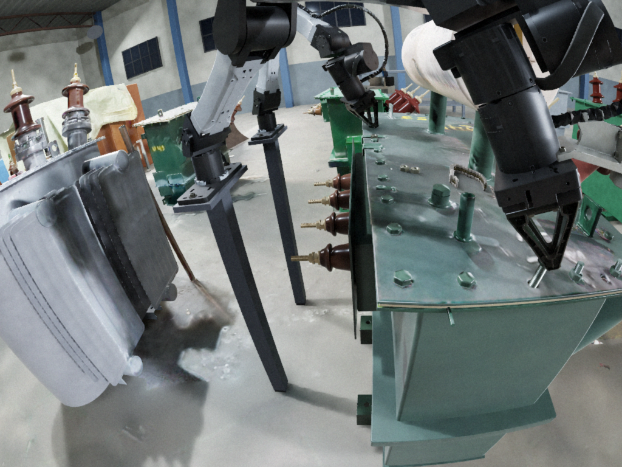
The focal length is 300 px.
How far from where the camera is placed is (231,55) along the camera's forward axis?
13.05 inches

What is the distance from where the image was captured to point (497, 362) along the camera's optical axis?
345 millimetres

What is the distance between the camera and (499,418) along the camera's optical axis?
416 mm

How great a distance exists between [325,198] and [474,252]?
0.49 meters

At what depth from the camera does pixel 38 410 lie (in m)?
0.85

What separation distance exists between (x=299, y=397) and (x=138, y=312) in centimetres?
89.5

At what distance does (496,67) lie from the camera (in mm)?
156

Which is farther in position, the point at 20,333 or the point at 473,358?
the point at 20,333

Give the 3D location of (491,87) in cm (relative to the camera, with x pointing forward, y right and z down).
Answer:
(16.6, 12.3, -9.9)

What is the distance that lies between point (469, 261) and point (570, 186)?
144mm

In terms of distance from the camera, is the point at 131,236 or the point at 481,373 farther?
the point at 131,236

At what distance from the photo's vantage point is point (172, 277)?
137.4 centimetres

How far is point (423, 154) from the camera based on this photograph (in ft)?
1.85

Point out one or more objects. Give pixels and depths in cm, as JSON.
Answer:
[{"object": "metal link band", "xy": [452, 169], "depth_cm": 44.5}]

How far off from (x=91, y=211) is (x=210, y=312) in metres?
0.74

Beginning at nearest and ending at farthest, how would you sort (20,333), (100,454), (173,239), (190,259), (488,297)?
(488,297), (20,333), (100,454), (173,239), (190,259)

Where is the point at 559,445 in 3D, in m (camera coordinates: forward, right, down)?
(0.576, 0.803, 0.685)

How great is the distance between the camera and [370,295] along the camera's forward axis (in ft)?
1.69
